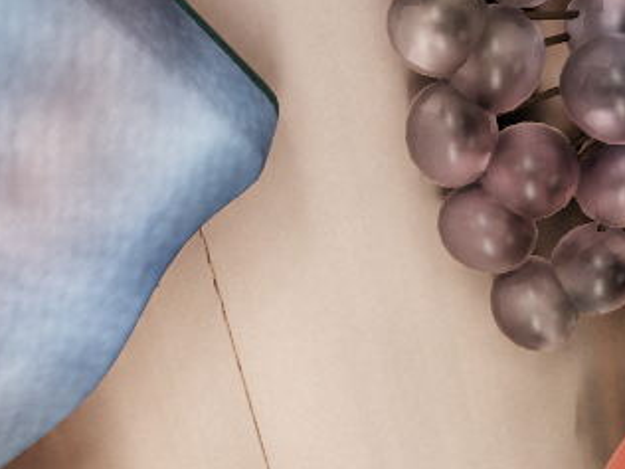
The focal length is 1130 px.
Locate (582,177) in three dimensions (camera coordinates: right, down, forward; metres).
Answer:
(0.050, -0.011, 0.203)

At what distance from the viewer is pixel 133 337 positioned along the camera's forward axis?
0.232 m

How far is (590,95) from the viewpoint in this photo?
18.1 cm

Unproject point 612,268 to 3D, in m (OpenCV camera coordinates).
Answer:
(0.056, 0.006, 0.204)

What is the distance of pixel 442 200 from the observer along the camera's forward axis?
0.719ft

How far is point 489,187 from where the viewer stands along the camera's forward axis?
20.3cm

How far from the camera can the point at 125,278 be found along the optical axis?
19.4 centimetres

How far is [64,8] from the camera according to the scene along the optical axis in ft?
0.587

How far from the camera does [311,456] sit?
0.788 feet

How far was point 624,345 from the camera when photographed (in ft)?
0.749

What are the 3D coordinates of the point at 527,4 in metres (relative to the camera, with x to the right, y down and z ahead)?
(0.037, -0.040, 0.192)

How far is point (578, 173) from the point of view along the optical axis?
0.664ft
